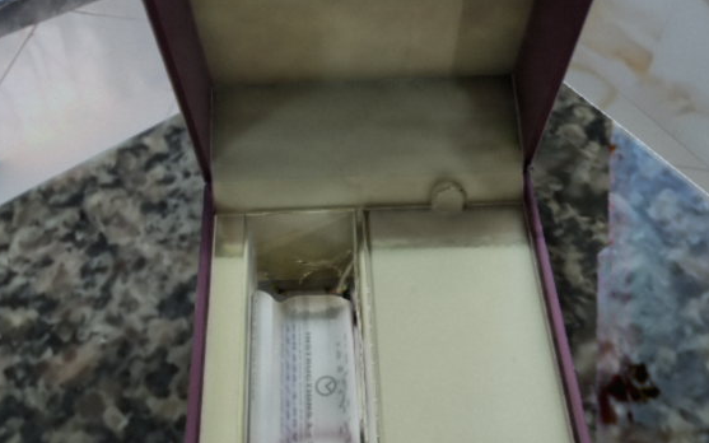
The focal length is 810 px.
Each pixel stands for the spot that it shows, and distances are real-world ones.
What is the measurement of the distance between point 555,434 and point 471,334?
37mm

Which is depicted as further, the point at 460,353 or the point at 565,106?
the point at 565,106

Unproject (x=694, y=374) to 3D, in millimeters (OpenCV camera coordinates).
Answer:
(118, 53, 284)

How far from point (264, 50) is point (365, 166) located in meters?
0.05

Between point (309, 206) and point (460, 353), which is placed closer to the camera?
point (460, 353)

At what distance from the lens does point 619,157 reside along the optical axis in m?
0.34

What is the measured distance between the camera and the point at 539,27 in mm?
242

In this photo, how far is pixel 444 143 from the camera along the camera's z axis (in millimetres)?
270

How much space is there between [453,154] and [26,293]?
0.17 m

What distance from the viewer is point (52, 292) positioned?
0.30 m

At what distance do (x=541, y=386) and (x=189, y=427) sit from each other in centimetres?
10.0

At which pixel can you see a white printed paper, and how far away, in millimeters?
(280,420), 259 millimeters

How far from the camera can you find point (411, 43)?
261mm

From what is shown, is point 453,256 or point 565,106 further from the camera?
point 565,106

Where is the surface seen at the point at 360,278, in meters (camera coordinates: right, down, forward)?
(0.002, 0.018, 0.254)

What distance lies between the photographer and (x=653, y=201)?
1.076ft

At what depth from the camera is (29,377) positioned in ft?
0.93

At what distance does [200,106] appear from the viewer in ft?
0.82
